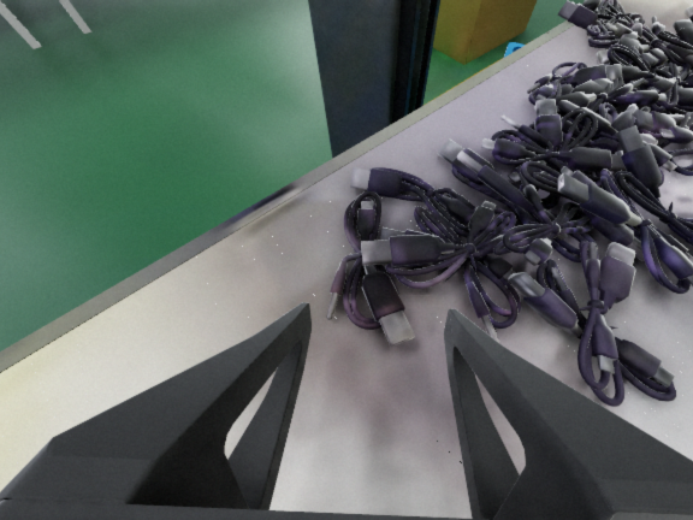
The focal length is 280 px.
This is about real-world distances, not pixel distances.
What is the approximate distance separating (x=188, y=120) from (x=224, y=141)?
0.240m

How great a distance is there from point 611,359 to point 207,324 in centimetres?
18.3

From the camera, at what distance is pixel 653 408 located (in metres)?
0.108

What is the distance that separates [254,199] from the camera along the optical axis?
1.176m

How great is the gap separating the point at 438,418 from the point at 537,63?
0.971 ft

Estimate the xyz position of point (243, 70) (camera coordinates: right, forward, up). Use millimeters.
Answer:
(-527, 1606, 1018)

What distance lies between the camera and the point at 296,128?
1360 millimetres

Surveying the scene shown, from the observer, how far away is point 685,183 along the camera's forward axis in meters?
0.161

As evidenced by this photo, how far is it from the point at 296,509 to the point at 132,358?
9.7 centimetres

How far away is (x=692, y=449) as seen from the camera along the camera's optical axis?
10.0 cm

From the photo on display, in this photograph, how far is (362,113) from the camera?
0.367 m

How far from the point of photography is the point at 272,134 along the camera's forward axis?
1.351m

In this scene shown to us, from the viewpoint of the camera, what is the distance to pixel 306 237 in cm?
16.5

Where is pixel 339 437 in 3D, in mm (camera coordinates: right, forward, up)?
(-1, 118, -73)

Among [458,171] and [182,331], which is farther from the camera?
[458,171]

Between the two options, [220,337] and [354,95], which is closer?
[220,337]

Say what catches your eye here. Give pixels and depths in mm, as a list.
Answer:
- black cord [388,300]: 134 mm

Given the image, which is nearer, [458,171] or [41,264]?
[458,171]
